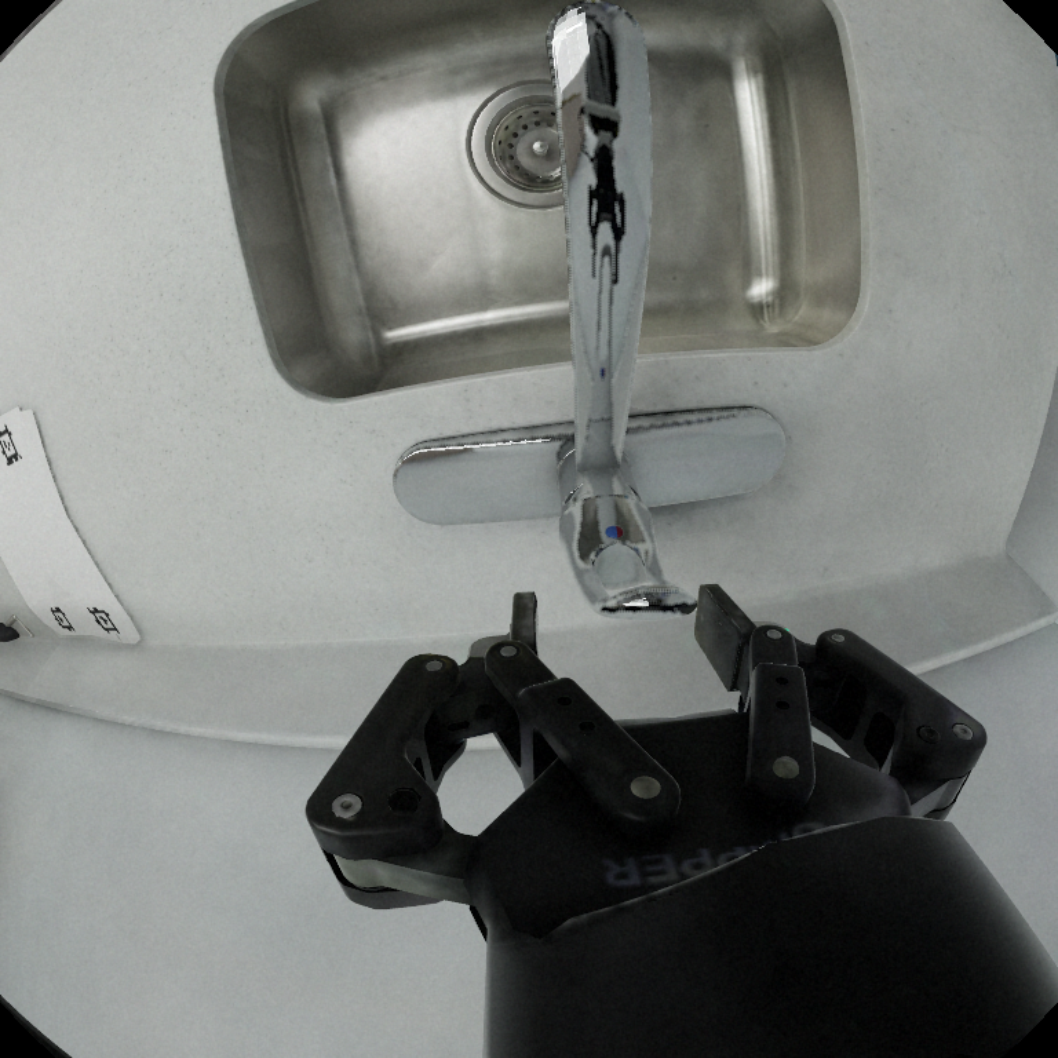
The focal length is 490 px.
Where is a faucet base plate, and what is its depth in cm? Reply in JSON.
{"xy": [511, 467], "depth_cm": 28.6}
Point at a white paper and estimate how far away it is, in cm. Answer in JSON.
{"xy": [44, 569], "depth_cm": 36.2}
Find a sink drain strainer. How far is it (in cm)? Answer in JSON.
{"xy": [528, 146], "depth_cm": 33.2}
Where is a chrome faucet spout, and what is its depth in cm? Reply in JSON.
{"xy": [595, 121], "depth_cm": 9.0}
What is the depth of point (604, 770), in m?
0.073
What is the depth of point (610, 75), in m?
0.081
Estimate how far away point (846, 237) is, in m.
0.245
